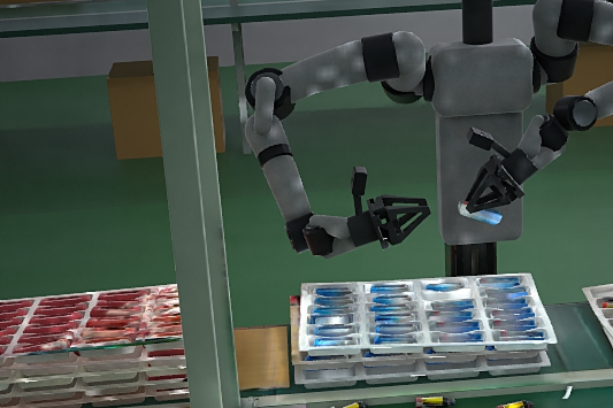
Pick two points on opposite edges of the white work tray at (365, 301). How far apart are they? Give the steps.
Actual span ≈ 46.2 cm
Edges: (300, 318), (544, 310)
Span in pixels = sqrt((544 - 300)^2 + (318 - 310)^2) = 244 px
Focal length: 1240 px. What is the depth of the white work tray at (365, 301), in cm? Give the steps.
Depth = focal length * actual span / span in pixels = 1240 * 46.2 / 244 = 234.8 cm
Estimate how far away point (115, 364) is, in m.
2.167
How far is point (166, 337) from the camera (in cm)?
214.0
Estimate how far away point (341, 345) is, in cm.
222.5
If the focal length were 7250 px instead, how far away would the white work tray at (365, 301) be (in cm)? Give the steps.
Depth = focal length * actual span / span in pixels = 7250 * 46.2 / 244 = 1372.7 cm
